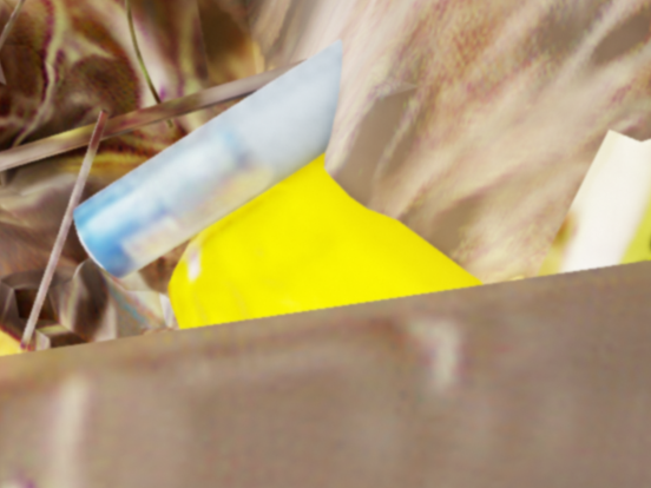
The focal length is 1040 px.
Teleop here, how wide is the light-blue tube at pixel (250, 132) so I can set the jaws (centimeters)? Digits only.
4

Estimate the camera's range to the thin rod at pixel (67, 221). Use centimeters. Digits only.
51

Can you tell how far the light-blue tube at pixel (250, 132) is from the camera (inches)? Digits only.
18

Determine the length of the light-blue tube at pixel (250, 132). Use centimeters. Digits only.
14

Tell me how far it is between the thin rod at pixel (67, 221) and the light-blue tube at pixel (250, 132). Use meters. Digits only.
0.11

